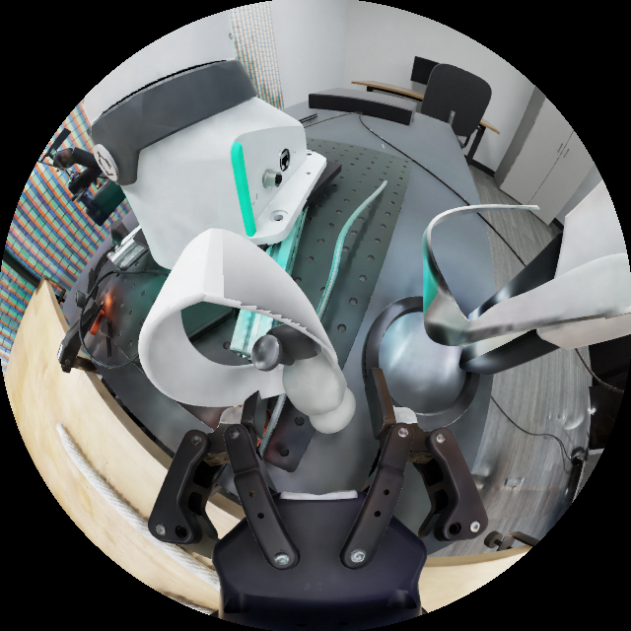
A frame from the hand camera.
* **the surface at [101, 349] side relative to gripper (left/right):** Left.
* **gap fingertips the surface at [468, 218]:** 12.1 inches.
* **the surface at [215, 104] lateral side relative to the gripper:** Left.
* **the surface at [101, 349] range from camera:** 6.6 inches.
* **the surface at [215, 104] offset from fingertips along pointing direction:** 1.7 inches.
